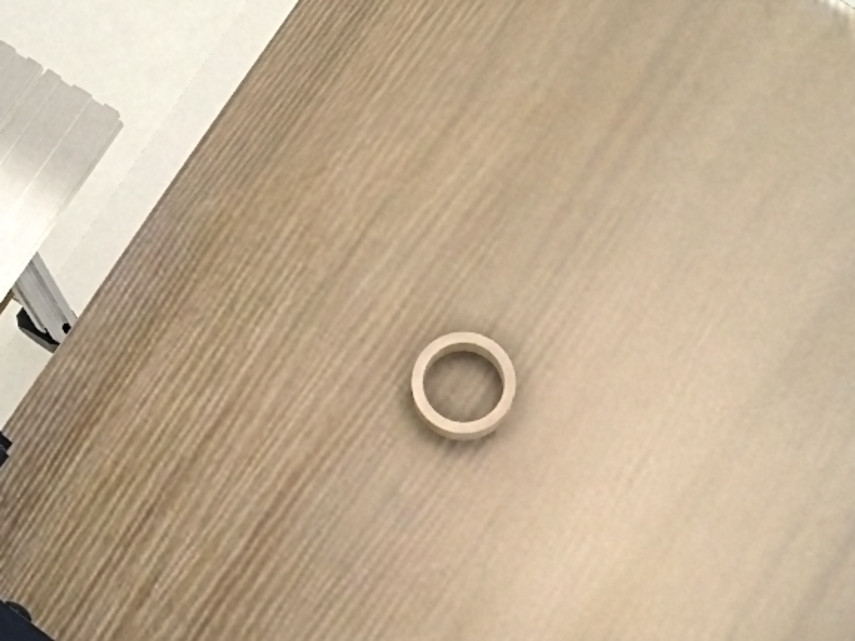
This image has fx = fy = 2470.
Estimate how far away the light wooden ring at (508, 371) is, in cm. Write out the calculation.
Actual size ≈ 4.3 cm
Edges: (463, 332), (463, 440)
Size in pixels = 440 − 332 = 108 px
Depth = focal length × actual size / size in pixels = 2470 × 4.3 / 108 = 98.3 cm
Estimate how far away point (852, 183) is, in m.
1.00
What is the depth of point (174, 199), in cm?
100.4
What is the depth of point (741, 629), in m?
0.96
